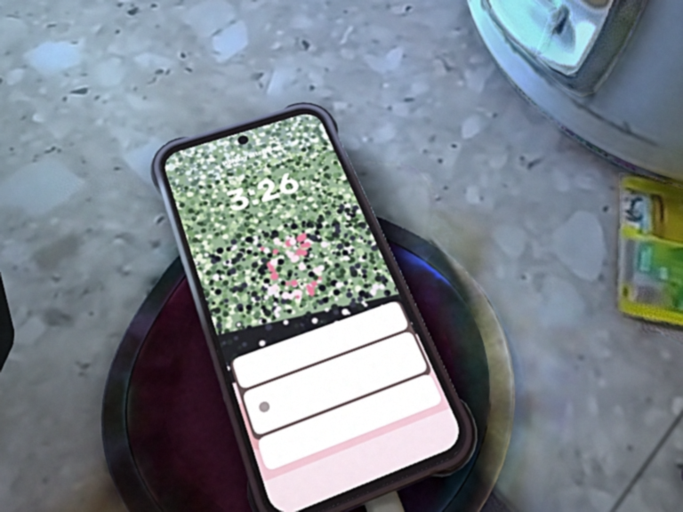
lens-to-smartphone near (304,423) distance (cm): 22.8
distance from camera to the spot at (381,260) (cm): 25.5
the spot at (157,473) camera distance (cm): 22.8
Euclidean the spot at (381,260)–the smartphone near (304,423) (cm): 7.1
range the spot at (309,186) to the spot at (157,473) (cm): 12.7
